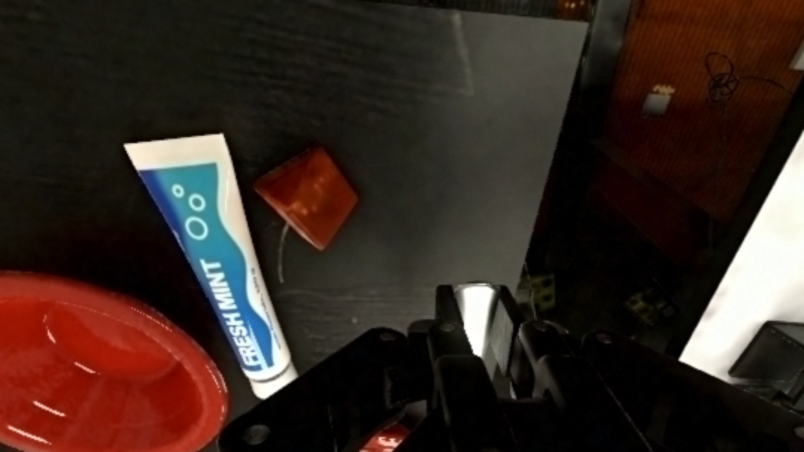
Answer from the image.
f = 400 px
<question>Sideways and up-down adjustment to point the claw at the orange red block, in inches?</question>
<answer>3in left; 1in up</answer>
<question>Left/right offset of the toothpaste tube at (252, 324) with respect to the end effector, in inches?</question>
<answer>5in left</answer>
<question>Report the depth value at the toothpaste tube. In inches, please.</question>
<answer>10in</answer>
<question>How far ahead, along the approach direction, is the red bowl at (17, 370) from the gripper fingers, in inches?</question>
<answer>4in</answer>
<question>Quick check: fingertips to the orange red block, along the approach axis, how far, in inches?</question>
<answer>3in</answer>
<question>Compute the lateral displacement of the red bowl at (17, 370) from the center of the fingertips. In inches, please.</question>
<answer>12in left</answer>
